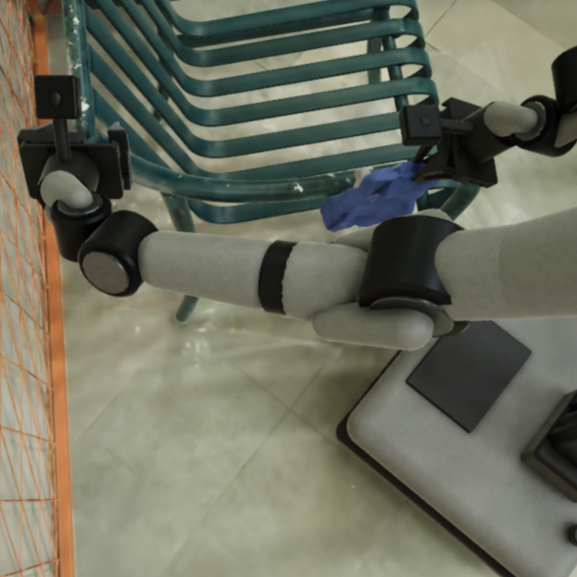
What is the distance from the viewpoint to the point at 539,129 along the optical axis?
0.825 m

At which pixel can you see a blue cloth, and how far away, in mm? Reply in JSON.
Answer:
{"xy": [378, 194], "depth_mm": 1030}

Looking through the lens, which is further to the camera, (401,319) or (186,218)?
(186,218)

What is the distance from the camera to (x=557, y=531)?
1.369 m

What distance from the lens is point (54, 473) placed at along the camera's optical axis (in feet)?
4.907

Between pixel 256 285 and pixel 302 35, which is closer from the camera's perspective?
pixel 256 285

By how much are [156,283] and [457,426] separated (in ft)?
2.883

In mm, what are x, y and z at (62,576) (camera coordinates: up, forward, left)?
(-554, 1466, 435)

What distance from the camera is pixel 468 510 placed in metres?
1.374

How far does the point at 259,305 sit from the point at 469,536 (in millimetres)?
923

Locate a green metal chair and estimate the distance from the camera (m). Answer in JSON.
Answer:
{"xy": [298, 182], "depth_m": 1.122}

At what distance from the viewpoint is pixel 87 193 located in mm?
726

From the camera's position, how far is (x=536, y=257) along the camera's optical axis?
0.505 m

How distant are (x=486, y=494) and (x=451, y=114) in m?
0.747

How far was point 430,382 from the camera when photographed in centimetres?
143.2

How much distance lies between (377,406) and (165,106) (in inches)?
25.50

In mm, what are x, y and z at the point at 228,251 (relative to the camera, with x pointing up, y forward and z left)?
(31, 661, 51)

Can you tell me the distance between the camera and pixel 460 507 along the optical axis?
137.7cm

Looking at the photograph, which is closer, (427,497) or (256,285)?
(256,285)
